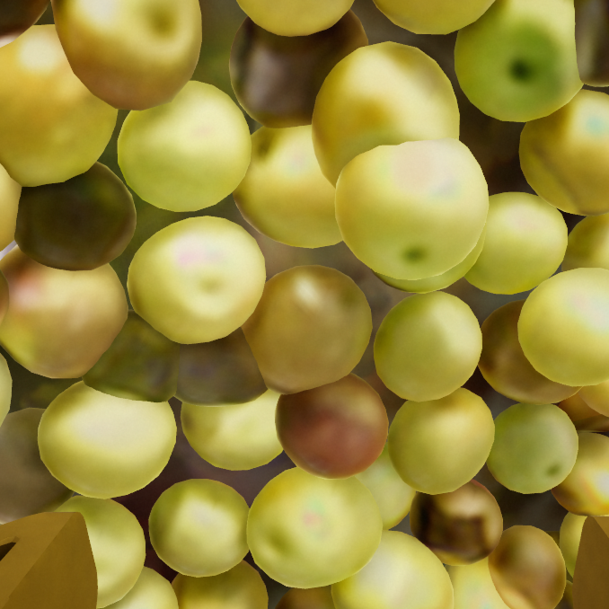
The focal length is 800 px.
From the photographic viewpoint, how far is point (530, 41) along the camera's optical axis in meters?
0.215

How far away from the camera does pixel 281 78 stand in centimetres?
20.6

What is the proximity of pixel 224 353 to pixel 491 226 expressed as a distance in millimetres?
91

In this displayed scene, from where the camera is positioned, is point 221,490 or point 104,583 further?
point 221,490

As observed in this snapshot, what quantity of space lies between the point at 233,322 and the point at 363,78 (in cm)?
7.9

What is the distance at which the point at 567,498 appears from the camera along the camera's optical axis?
30.4cm

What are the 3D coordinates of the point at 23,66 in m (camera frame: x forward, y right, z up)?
(0.187, -0.066, 0.056)

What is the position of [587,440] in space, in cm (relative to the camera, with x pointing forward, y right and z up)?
(30.6, 10.8, -5.2)

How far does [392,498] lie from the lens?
0.918ft

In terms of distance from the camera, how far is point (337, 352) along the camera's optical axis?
23.6 centimetres

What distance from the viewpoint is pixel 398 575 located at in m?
0.265

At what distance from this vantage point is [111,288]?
8.80 inches

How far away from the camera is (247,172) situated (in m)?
0.220

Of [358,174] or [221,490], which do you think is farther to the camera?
[221,490]

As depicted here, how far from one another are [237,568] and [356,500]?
6.3cm

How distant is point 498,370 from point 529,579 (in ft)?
0.238
